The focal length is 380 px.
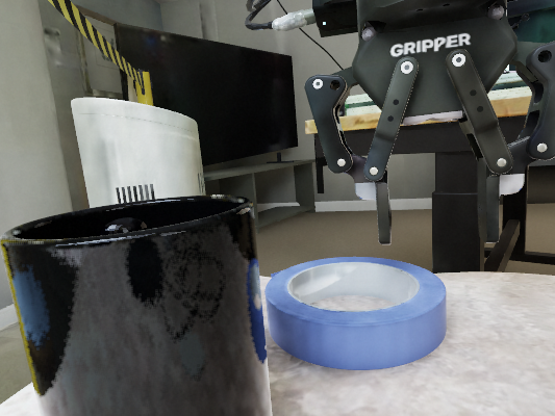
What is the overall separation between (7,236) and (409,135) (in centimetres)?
72.1

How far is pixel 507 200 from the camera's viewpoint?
162.5 centimetres

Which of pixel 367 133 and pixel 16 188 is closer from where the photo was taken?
pixel 367 133

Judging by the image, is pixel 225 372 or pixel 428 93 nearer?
pixel 225 372

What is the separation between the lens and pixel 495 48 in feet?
0.64

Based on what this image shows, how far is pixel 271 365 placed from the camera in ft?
0.66

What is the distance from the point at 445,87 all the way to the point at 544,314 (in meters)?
0.15

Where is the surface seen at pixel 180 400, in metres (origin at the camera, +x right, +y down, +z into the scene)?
(-0.027, 0.055, 0.108)

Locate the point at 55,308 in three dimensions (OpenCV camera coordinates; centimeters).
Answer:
(-5.8, 2.6, 10.0)

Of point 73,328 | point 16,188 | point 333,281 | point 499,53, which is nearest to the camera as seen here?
point 73,328

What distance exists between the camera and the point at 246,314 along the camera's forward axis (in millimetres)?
123

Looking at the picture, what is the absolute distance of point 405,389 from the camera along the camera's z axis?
174 millimetres

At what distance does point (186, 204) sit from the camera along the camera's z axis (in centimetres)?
17.0

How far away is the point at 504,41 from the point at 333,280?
178 mm

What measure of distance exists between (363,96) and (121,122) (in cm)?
49.5

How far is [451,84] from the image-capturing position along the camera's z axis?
0.665ft

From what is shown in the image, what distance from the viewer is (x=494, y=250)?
124.9 centimetres
